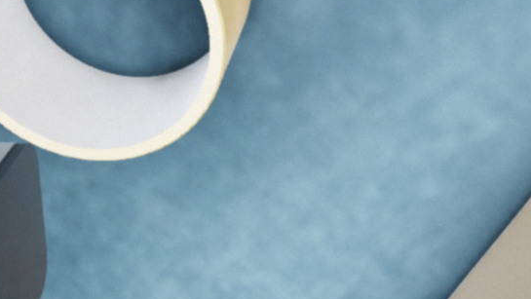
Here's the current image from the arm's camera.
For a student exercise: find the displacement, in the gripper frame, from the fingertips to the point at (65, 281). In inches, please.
3.9 to the left, 5.7 down, 9.7 forward
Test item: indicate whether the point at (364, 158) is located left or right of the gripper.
right
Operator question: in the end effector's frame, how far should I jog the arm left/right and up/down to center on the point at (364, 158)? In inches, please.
0.8 to the right, 3.2 down
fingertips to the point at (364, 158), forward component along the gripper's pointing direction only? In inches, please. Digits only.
8.8
